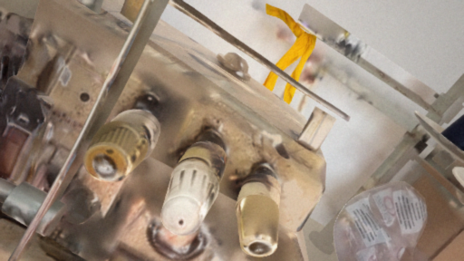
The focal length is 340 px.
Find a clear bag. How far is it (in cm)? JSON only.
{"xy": [391, 219], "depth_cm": 46.3}
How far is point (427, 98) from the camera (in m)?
0.464
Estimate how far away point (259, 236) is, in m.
0.121
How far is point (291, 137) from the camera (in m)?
0.173
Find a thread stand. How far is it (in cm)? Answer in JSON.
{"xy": [447, 102], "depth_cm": 46.3}
